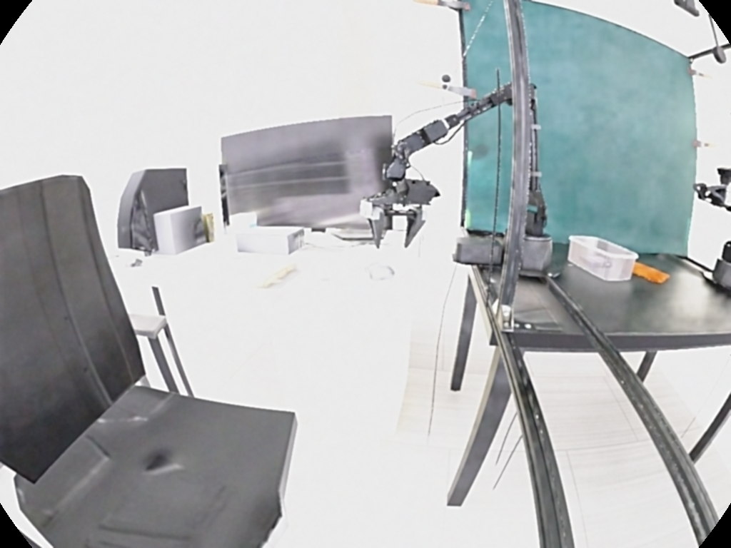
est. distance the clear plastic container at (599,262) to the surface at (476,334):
47 in
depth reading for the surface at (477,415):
24 in
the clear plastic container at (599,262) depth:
25 in
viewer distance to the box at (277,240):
34 in
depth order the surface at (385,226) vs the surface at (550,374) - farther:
the surface at (550,374)
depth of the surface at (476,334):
69 in
